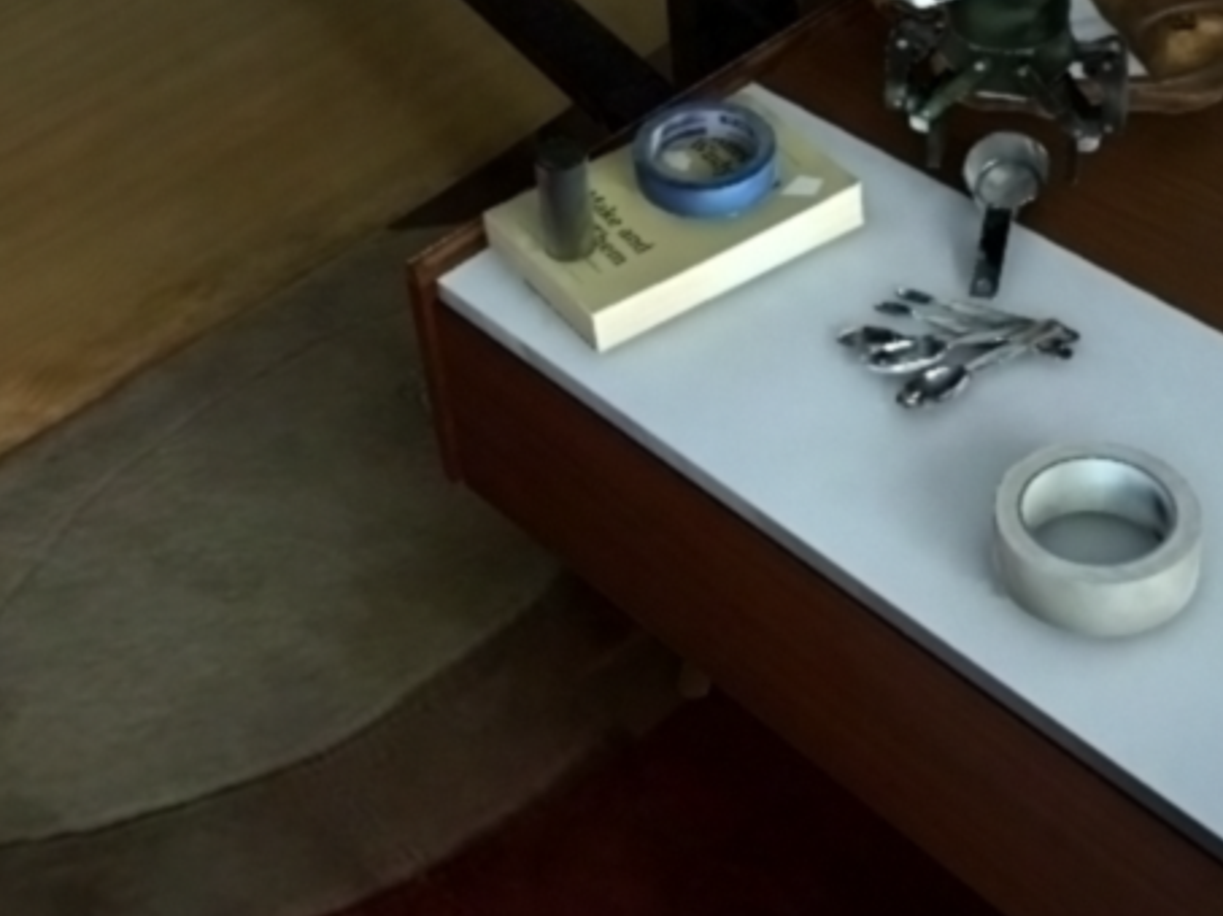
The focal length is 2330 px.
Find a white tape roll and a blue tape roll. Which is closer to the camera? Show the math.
White tape roll: pixel (1148, 487), depth: about 127.9 cm
Blue tape roll: pixel (730, 120), depth: about 156.1 cm
Comparison: 127.9 < 156.1
Closer to the camera: white tape roll
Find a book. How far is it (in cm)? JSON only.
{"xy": [654, 285], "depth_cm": 147.6}
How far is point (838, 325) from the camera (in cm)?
146.8
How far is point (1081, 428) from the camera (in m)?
1.367
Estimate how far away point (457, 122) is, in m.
2.408
